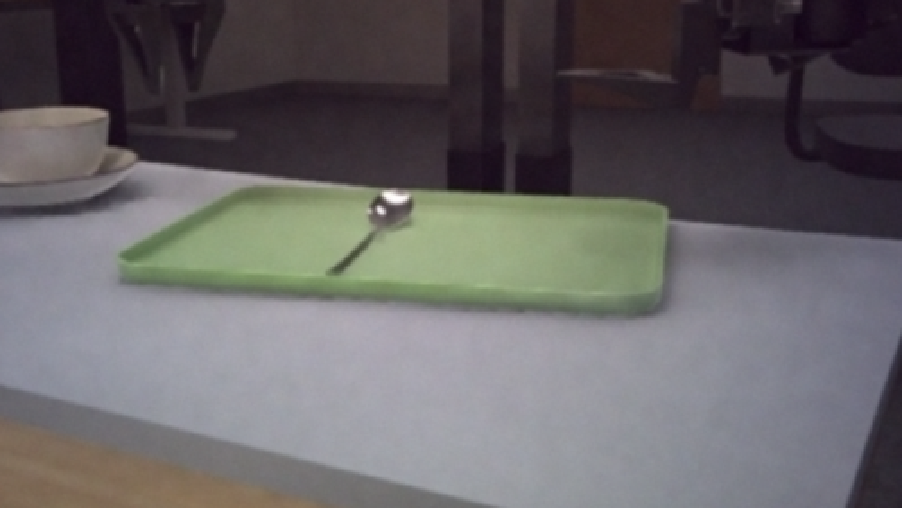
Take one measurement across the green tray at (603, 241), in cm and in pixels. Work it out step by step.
True size ~ 38.6 cm
Edges: (147, 236), (665, 259)
Size in the image = sqrt((665 - 147)**2 + (259 - 236)**2) = 519 px
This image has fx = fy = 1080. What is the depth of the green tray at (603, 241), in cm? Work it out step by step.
Distance = focal length * true size / size in the image = 1080 * 38.6 / 519 = 80.3 cm
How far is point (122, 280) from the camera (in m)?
0.743
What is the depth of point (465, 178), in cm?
138.9
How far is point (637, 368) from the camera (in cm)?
58.0
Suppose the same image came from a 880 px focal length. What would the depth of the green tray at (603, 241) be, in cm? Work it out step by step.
Distance = focal length * true size / size in the image = 880 * 38.6 / 519 = 65.4 cm
